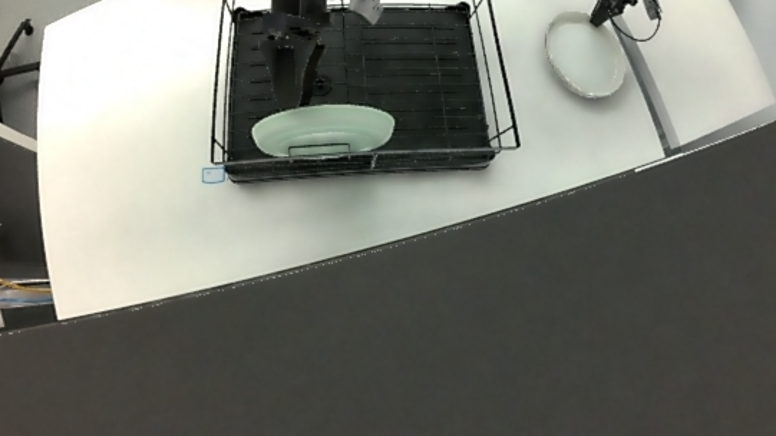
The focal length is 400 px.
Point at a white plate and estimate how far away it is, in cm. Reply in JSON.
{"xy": [591, 50], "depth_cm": 69.3}
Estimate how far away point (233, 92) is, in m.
0.571
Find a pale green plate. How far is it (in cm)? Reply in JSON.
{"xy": [287, 131], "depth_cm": 42.9}
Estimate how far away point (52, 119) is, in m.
0.553
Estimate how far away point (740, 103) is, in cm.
76.3
